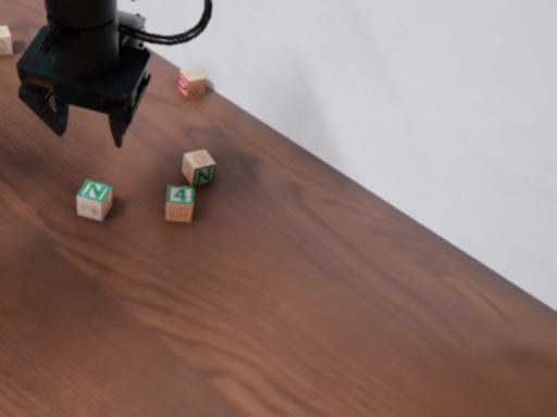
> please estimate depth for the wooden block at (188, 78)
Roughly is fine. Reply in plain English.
The distance from the camera to the wooden block at (188, 78) comes out to 0.89 m.
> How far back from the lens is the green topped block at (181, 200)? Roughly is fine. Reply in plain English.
From where the picture was taken, the green topped block at (181, 200) is about 0.71 m away.
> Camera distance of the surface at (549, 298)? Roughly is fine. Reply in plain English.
The camera is separated from the surface at (549, 298) by 0.74 m.
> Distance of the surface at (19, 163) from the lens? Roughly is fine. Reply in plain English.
The camera sees the surface at (19, 163) at a depth of 0.75 m.
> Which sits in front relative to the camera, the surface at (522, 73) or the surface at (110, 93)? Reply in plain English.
The surface at (522, 73) and the surface at (110, 93) differ in depth, and the closer of them is the surface at (110, 93).
